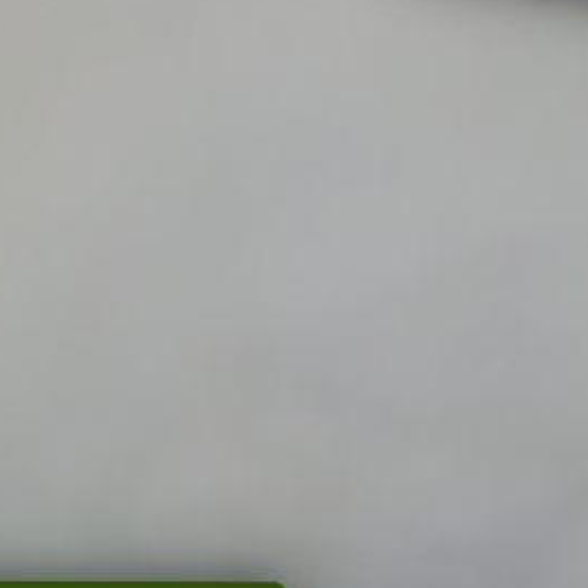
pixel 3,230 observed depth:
9 cm
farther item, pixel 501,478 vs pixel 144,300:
pixel 501,478
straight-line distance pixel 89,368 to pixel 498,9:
7 cm
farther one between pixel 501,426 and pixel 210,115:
pixel 501,426
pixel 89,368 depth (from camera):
10 cm
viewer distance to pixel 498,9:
9 cm
